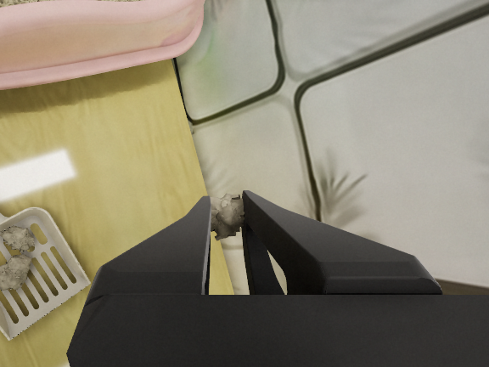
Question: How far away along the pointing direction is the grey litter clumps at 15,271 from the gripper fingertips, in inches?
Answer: 5.8 inches

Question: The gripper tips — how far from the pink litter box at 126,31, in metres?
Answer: 0.243 metres

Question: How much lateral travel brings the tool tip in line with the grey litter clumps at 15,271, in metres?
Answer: left by 0.209 metres

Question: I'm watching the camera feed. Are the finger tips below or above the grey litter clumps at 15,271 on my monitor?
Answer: above

